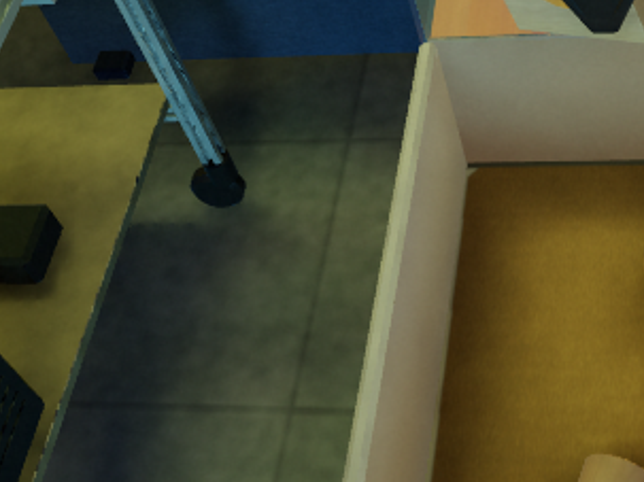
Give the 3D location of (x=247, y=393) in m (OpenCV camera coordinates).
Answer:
(-0.065, 0.136, 1.103)

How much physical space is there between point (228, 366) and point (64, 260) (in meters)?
0.19

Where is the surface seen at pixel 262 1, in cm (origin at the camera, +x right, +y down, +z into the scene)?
(-6.4, -25.5, 127.1)

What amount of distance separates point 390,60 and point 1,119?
409 mm

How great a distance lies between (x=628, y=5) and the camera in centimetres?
41.7

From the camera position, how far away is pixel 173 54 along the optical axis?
106.3 cm

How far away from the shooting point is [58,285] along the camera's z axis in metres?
1.00

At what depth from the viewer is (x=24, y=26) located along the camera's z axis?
1.48 meters

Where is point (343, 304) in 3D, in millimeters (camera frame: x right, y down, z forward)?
(20, 59, 1130)

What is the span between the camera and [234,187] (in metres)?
1.20

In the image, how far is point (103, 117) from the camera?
1.10 meters

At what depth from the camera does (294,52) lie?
1.33 m

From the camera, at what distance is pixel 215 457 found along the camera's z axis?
3.527ft

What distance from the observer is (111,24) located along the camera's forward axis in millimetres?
1348
